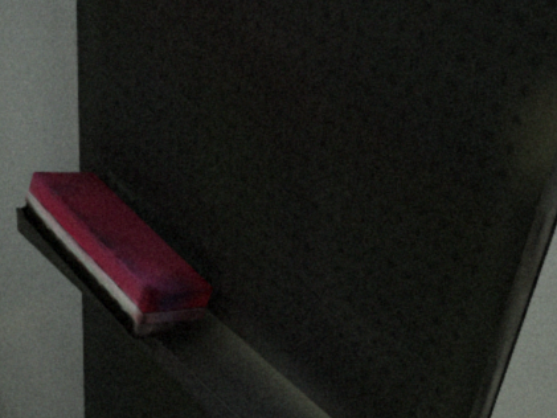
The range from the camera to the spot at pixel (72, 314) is 75.2 cm.
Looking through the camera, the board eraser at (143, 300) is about 53.9 cm away.
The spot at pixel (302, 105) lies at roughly 47.5 cm from the camera.
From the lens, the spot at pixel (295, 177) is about 49.7 cm away.
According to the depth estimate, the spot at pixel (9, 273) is 81.5 cm from the camera.
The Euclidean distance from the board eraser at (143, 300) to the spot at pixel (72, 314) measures 22.9 cm.
